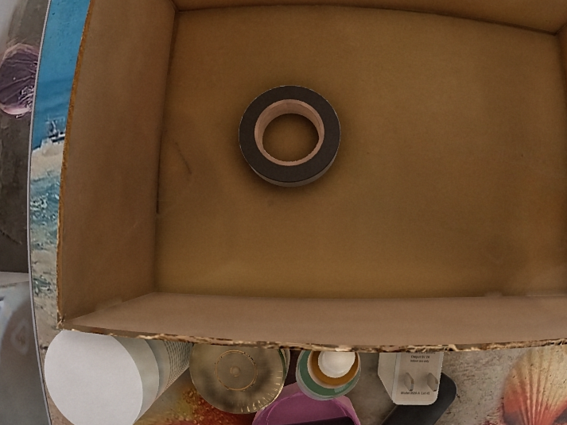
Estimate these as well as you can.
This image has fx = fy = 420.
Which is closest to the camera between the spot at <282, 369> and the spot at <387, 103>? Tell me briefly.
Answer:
Going with the spot at <282, 369>.
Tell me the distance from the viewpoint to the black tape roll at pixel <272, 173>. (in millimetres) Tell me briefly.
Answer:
About 237 millimeters from the camera.
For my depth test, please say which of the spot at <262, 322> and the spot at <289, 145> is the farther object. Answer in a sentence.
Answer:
The spot at <289, 145> is deeper.
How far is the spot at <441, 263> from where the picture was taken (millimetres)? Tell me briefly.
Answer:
Approximately 245 millimeters.
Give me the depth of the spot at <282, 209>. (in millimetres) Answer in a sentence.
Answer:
That's 254 millimeters.
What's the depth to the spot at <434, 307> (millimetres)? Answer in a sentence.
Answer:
It's roughly 215 millimeters from the lens.
